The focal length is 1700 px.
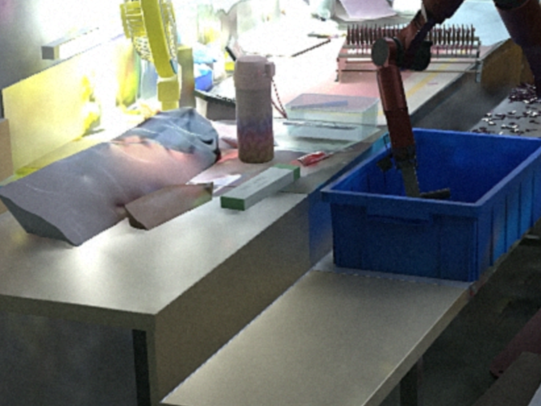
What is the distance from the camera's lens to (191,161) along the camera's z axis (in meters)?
3.198

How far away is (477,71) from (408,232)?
2.860 feet

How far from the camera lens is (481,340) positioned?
4730 mm

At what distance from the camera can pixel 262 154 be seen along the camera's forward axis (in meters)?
3.236

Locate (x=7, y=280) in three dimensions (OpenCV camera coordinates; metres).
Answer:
(-0.419, 0.123, 2.704)

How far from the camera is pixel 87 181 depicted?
9.753 ft

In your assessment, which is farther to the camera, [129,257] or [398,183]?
[398,183]

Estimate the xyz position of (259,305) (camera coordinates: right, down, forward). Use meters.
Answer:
(-0.018, 0.174, 2.905)

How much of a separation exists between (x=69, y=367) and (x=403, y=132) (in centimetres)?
93.6

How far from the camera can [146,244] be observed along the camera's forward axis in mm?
2837

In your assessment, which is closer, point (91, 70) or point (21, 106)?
point (21, 106)

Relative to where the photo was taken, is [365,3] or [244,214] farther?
[365,3]

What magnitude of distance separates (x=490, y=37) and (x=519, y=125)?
305 mm

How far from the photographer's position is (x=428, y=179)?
3.415m

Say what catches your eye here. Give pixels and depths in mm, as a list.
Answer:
- yellow fan [149,11]: 3265 mm
- green white small carton [244,199]: 2974 mm

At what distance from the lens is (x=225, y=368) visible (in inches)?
106.22

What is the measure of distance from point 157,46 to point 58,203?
52.2 cm

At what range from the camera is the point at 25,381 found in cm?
339.0
